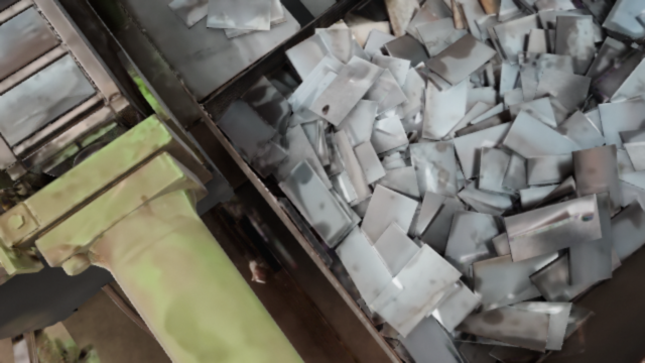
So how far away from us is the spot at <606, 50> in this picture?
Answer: 65.4 centimeters
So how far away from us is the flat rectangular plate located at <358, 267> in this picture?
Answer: 58.2 centimeters
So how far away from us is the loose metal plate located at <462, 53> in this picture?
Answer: 69.9 centimeters
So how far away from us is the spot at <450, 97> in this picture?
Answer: 66.9 centimeters
